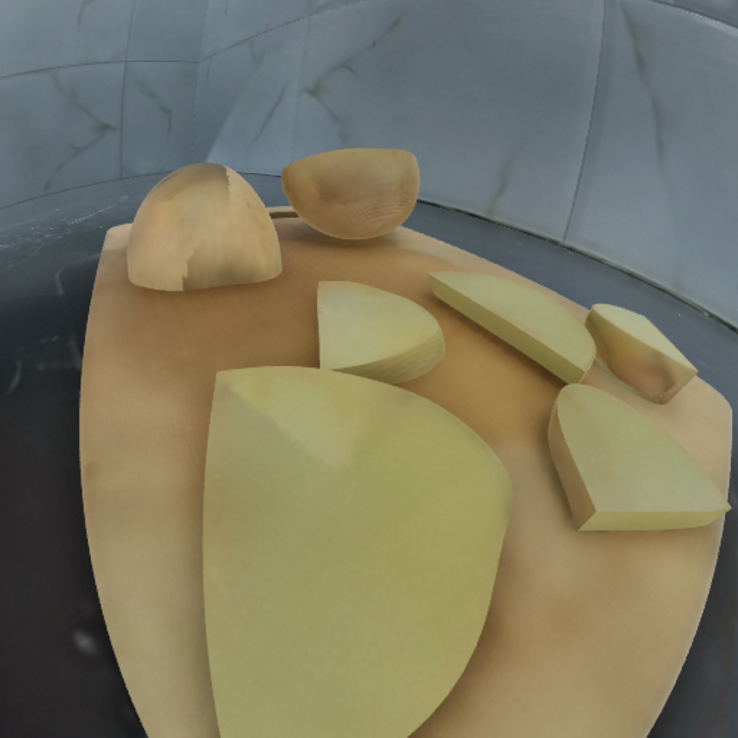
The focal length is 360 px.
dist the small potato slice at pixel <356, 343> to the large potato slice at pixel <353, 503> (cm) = 3.7
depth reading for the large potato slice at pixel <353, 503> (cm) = 3.7
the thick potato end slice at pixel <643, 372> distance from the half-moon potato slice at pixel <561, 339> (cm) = 2.5
